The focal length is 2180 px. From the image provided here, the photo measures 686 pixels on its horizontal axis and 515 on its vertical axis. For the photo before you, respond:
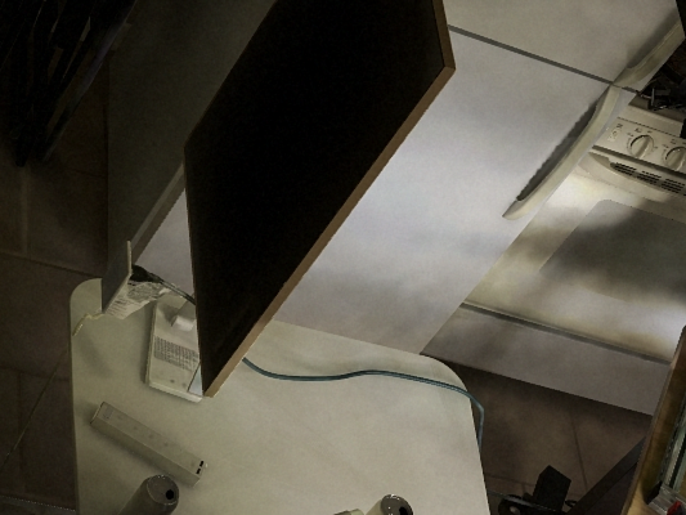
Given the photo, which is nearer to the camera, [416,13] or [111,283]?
[416,13]

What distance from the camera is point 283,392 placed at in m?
3.82

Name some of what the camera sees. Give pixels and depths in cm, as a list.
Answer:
- white power strip (173, 455): 356.7 cm

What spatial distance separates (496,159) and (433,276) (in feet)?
1.24

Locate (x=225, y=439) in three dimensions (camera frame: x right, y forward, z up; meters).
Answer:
(-0.198, 3.685, -0.307)

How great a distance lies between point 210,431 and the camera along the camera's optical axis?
367.9 centimetres

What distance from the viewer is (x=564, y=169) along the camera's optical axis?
14.631 ft

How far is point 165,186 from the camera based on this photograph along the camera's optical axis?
459.6 cm

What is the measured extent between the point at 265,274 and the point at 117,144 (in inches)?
82.28

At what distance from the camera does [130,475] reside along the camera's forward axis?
3.54 meters

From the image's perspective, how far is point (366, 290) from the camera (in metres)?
4.78

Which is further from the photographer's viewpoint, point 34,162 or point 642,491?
point 34,162

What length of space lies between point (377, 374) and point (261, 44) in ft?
3.17

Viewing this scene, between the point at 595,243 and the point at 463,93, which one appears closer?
the point at 463,93

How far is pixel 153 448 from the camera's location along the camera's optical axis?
139.96 inches

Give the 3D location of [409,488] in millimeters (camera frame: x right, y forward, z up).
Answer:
(117, 3824, -404)

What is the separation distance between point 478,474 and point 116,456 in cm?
72.2

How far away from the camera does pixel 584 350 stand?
512.2 cm
